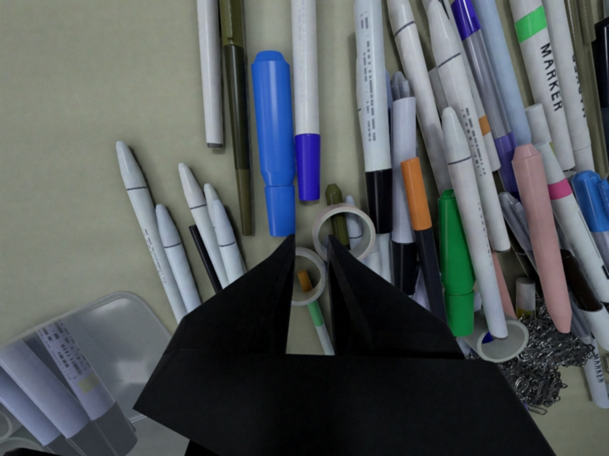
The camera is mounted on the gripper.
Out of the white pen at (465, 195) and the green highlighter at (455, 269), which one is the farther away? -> green highlighter
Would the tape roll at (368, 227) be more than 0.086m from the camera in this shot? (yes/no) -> Yes
